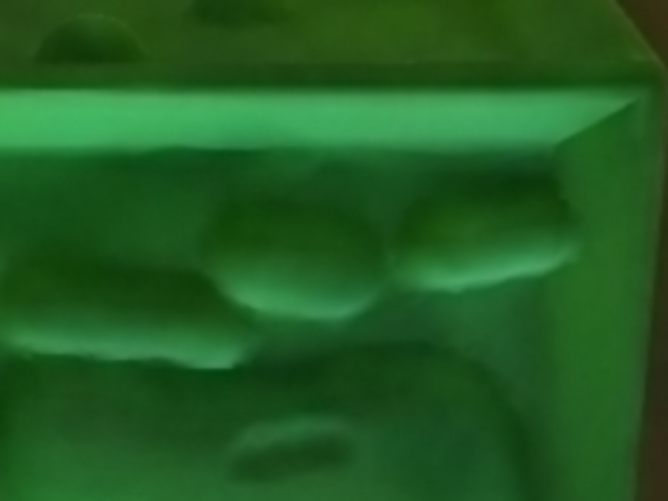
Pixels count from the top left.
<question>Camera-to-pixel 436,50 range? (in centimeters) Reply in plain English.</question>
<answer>It's roughly 16.6 centimetres from the lens.</answer>
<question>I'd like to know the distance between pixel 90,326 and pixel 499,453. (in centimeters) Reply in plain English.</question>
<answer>I get 3.1 centimetres.</answer>
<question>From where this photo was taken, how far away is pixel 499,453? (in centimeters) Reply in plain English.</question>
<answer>It's roughly 16.3 centimetres from the lens.</answer>
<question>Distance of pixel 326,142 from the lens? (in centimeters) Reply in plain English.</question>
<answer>Approximately 15.4 centimetres.</answer>
